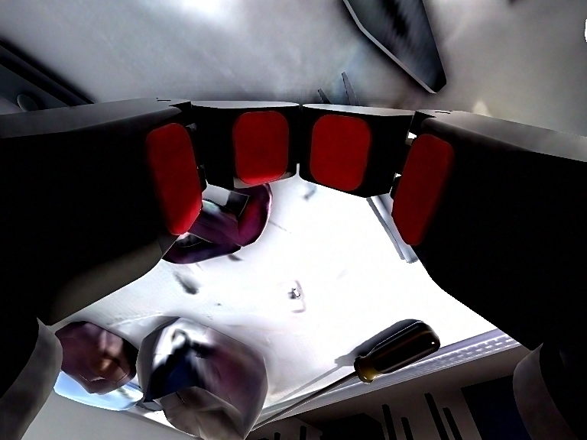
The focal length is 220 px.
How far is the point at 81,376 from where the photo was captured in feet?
0.836

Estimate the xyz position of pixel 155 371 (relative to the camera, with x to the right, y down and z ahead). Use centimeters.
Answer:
(-13.0, 14.3, 20.6)

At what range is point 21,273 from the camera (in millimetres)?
44

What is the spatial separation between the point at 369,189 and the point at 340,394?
1.126 ft

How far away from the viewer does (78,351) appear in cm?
24.8

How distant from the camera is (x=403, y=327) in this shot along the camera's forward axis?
231 millimetres

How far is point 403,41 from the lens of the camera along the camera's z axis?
0.350 ft

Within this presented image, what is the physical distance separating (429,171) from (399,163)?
44 mm

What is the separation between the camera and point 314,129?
4.23 inches

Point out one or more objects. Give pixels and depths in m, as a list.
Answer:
- long screwdriver [400, 350]: 0.218 m

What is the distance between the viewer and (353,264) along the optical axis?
19.2 cm

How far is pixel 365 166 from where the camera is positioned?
10.1cm

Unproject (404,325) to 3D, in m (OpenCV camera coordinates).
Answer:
(0.117, 0.111, 0.230)

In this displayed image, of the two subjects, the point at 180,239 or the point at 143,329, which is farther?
the point at 143,329

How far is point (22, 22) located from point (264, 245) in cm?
19.2

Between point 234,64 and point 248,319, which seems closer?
point 234,64

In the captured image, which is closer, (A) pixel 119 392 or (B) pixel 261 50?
(B) pixel 261 50

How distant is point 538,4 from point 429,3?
5.0 cm
